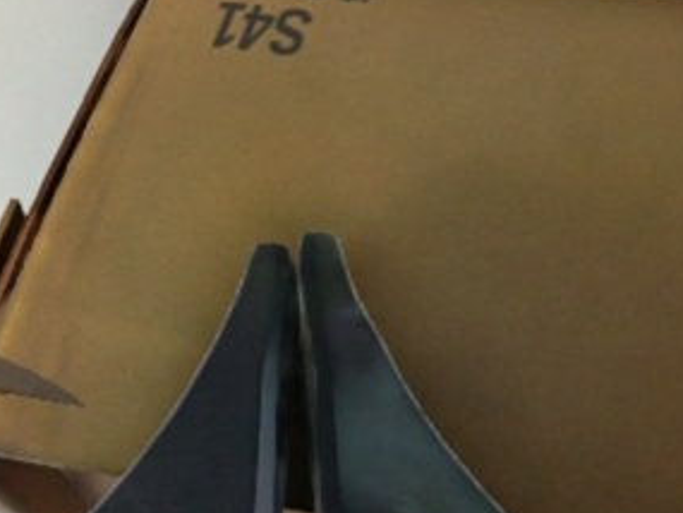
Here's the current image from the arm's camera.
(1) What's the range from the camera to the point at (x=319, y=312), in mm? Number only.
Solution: 122
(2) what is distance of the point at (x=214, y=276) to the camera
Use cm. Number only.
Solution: 16.2
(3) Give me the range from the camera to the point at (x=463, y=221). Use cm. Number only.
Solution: 16.7
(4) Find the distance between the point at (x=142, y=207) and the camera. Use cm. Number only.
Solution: 17.1
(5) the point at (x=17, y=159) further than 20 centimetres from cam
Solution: Yep
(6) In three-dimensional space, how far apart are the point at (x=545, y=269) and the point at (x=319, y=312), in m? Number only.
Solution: 0.056
